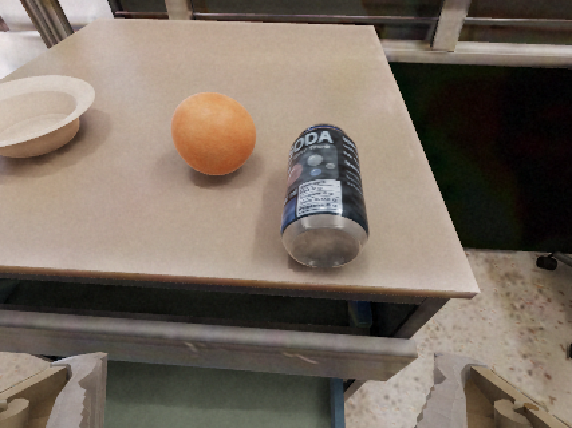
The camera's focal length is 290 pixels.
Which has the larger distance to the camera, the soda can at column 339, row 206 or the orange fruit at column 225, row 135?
The orange fruit.
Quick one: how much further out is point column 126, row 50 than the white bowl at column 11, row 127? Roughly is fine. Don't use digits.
Seventeen centimetres.
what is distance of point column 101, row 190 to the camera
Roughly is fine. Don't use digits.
Twenty-nine centimetres.
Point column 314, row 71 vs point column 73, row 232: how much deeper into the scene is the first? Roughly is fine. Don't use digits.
Twenty-two centimetres.
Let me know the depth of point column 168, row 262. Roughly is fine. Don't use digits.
Twenty-four centimetres.
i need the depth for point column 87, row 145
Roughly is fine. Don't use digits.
Thirty-four centimetres.
